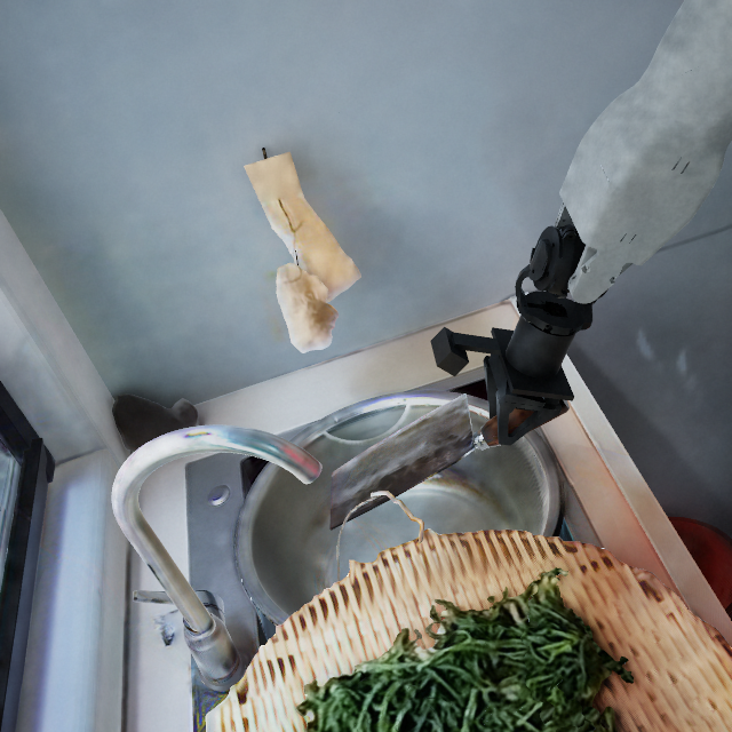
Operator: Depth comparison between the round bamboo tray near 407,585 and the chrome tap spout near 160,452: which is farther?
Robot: the round bamboo tray
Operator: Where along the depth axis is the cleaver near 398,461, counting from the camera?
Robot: 106.8 cm
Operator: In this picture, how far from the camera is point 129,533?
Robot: 79.4 cm
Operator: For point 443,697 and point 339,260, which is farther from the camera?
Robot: point 339,260
